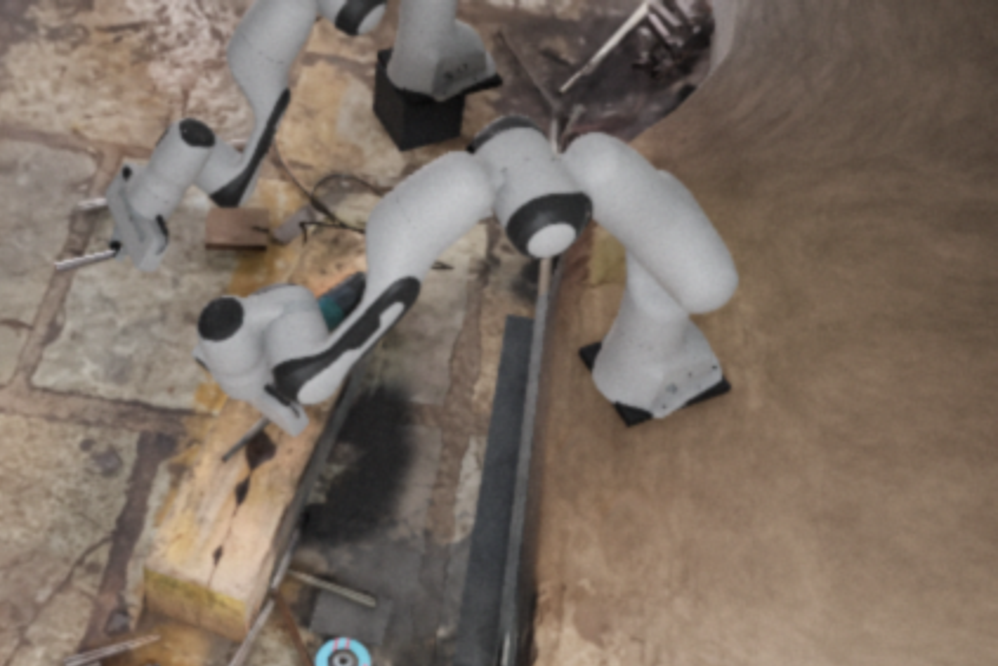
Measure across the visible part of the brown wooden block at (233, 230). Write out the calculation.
Actual span ≈ 12.2 cm
Edges: (205, 230), (268, 230)
Span in the image = 268 - 205 = 63 px
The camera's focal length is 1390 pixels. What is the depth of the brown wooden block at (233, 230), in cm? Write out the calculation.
Distance = focal length · actual span / span in the image = 1390 · 12.2 / 63 = 269.2 cm
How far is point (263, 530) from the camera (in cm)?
212.2
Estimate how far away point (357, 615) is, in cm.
219.0
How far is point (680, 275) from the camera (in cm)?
202.2
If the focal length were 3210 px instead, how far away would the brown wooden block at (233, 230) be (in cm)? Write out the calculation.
Distance = focal length · actual span / span in the image = 3210 · 12.2 / 63 = 621.6 cm
